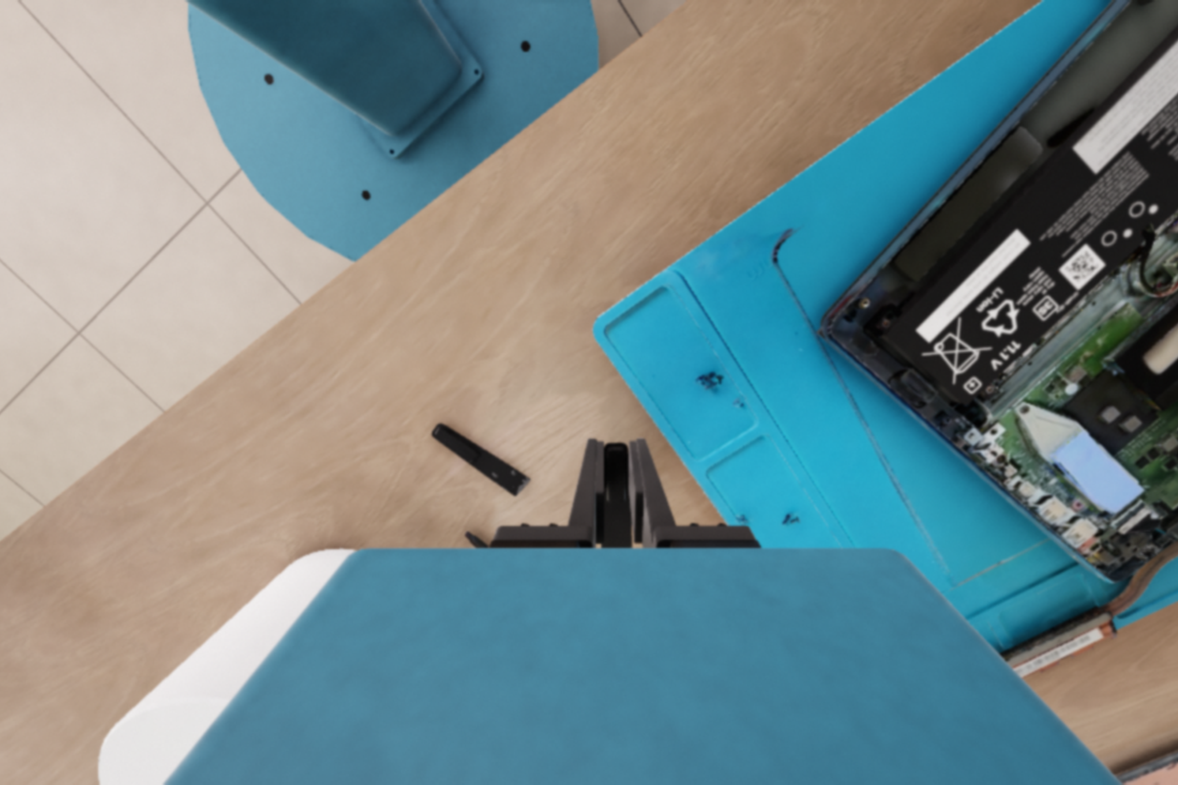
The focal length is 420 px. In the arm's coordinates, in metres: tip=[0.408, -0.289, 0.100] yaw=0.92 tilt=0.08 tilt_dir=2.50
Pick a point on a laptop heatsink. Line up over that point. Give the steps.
Laptop heatsink: pixel (1027, 654)
Spot straight below the gripper: (613, 425)
Error right in the picture: about 0.257 m
Error up in the picture: about -0.145 m
Picture right, in the arm's axes = (cos(yaw), sin(yaw)) = (cos(0.92), sin(0.92)) = (0.606, 0.796)
Picture up, in the arm's axes = (-sin(yaw), cos(yaw)) = (-0.796, 0.606)
Move = error right * picture right + error up * picture up = 0.257 * (0.606, 0.796) + (-0.145) * (-0.796, 0.606) = (0.271, 0.117) m
New position = tip + move = (0.408, -0.289) + (0.271, 0.117) = (0.679, -0.172) m
Distance to move = sqrt(0.271^2 + 0.117^2) = 0.295 m
Already lined up (within 0.02 m)? 0.295 >= 0.02, so no
